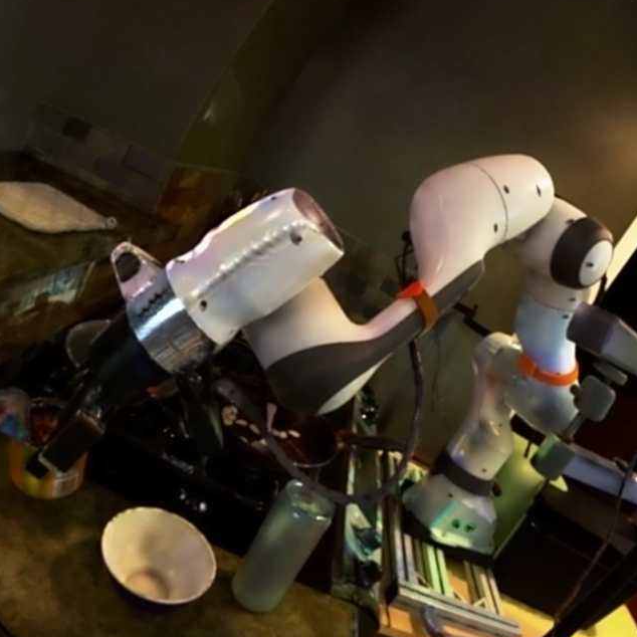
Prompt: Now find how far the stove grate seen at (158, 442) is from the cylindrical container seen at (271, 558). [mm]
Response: 247

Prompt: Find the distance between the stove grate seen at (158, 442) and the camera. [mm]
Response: 604

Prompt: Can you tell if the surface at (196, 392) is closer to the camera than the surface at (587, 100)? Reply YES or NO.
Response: YES

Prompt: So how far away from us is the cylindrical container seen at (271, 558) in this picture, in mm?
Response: 433

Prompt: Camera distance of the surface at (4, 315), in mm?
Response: 635

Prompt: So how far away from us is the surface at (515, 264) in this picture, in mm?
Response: 1483

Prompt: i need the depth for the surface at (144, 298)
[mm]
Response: 388

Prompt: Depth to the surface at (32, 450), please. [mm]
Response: 393

